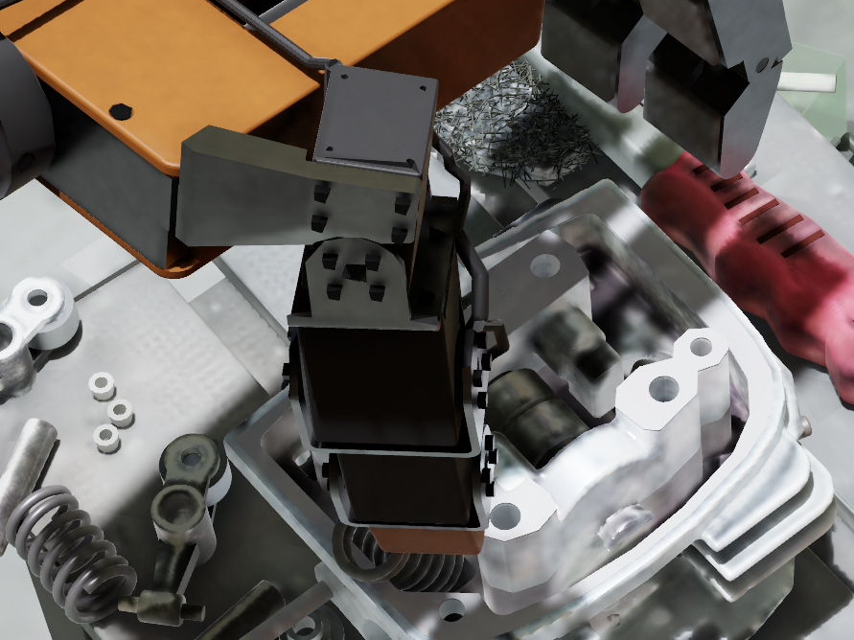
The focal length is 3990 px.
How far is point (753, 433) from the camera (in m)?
1.076
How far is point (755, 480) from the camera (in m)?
1.076
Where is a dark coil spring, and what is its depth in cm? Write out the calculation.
Position in the image: (49, 558)
Opposite edges: (24, 499), (114, 610)
Apparent size = sqrt((114 - 24)^2 + (610 - 499)^2) = 143 px
Physical size: about 4.1 cm
Depth = focal length * physical size / apparent size = 3990 * 4.1 / 143 = 114.4 cm
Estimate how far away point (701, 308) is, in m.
1.099
